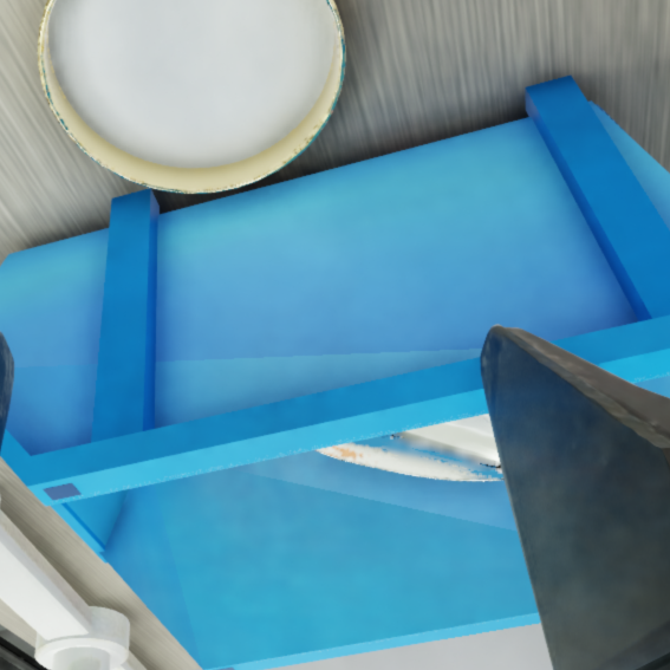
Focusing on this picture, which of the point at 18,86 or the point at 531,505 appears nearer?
the point at 531,505

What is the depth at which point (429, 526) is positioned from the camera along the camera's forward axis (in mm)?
325

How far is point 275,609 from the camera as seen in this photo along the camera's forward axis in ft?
1.033

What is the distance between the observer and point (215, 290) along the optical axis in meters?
0.241

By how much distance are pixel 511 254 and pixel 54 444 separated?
0.134m

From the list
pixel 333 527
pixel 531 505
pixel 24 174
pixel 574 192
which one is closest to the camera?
pixel 531 505

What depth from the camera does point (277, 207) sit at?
0.260m

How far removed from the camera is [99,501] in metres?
0.339

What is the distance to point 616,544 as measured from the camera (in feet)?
0.339

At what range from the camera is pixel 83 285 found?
10.02 inches

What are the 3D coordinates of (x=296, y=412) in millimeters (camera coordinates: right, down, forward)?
(-10, 19, 196)

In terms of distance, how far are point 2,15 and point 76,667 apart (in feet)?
1.286

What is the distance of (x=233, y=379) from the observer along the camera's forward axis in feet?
0.713

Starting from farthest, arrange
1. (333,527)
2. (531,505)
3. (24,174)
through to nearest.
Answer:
(333,527)
(24,174)
(531,505)

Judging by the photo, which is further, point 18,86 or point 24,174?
point 24,174

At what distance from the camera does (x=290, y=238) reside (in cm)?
24.9

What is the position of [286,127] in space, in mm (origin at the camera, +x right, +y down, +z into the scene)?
(-16, -65, 256)

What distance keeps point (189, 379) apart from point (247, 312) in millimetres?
27

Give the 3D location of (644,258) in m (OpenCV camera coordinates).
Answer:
(0.075, -0.019, 0.207)

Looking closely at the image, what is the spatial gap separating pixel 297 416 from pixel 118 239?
9.8 centimetres

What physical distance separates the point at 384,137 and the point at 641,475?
19.1 cm

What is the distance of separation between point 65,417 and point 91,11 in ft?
0.368
